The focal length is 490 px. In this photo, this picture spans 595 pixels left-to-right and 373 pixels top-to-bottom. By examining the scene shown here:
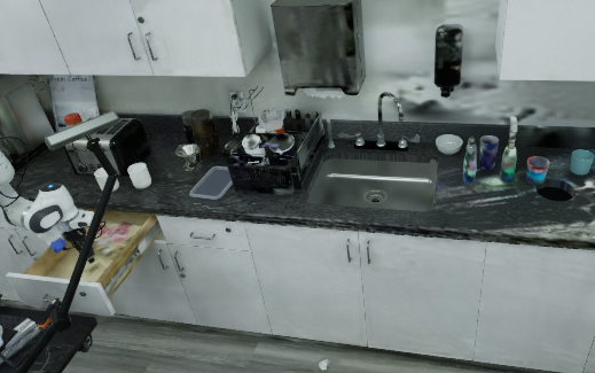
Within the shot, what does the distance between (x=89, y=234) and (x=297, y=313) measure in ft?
3.88

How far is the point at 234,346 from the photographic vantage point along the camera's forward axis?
252.6cm

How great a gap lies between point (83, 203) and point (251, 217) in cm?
77.4

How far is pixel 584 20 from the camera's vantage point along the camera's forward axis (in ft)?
4.71

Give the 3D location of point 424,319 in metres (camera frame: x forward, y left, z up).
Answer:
(2.040, -0.544, -0.568)

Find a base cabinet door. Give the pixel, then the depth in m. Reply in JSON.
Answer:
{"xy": [556, 331], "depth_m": 1.864}

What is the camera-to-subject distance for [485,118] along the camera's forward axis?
207.0 centimetres

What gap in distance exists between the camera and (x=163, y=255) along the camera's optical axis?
2271 millimetres

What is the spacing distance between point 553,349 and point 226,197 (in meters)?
1.50

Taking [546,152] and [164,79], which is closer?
[546,152]

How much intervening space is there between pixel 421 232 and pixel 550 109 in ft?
2.69

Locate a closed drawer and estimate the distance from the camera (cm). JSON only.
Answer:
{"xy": [204, 228], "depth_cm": 208.9}

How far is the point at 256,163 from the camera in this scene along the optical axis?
1932mm

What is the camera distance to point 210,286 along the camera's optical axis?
2.31 meters

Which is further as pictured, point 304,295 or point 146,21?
point 304,295

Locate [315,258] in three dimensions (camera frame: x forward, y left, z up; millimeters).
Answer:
(2007, -79, -297)

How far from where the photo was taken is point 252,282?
2.21 m

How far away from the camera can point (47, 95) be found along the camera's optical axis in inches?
107.75

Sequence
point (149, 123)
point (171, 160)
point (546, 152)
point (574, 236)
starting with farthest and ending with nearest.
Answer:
point (149, 123) > point (171, 160) > point (546, 152) > point (574, 236)
